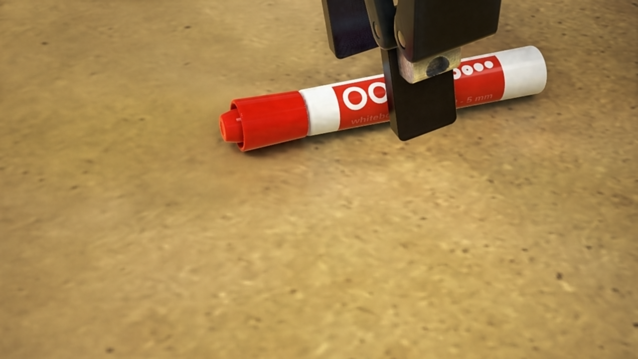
1. How far from the camera would you say the surface at 255,37 is?
17 inches
2. Depth estimate for the surface at 515,304, please.
12 inches
3. The surface at 163,357: more than 20 inches from the lens or not?
No
4. Is the surface at 112,66 at a shallower depth than the surface at 120,257?
No
5. distance from camera to the surface at 211,292?
12 inches
6. From the camera, how far is the surface at 323,238?
12 inches
